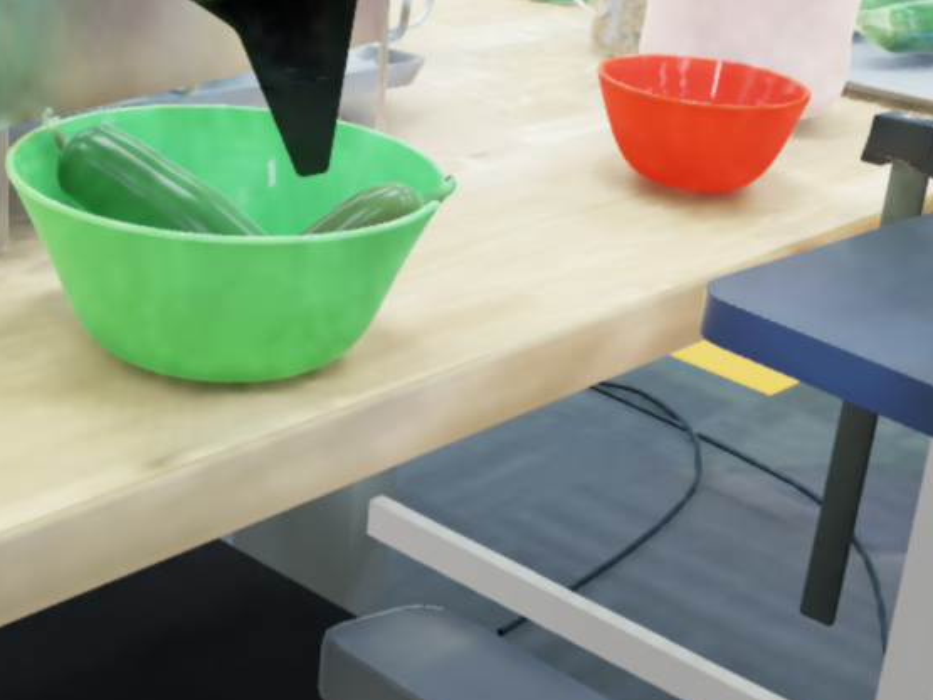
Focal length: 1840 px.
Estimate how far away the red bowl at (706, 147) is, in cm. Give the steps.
Actual span ~ 9.3 cm
Opposite edges: (607, 115), (793, 131)
Span in pixels = sqrt((793 - 607)**2 + (131 - 115)**2) = 187 px
Depth = focal length * actual span / span in pixels = 1840 * 9.3 / 187 = 91.5 cm
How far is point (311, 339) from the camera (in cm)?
65.5
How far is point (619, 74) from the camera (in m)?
0.967
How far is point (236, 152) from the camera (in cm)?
74.7
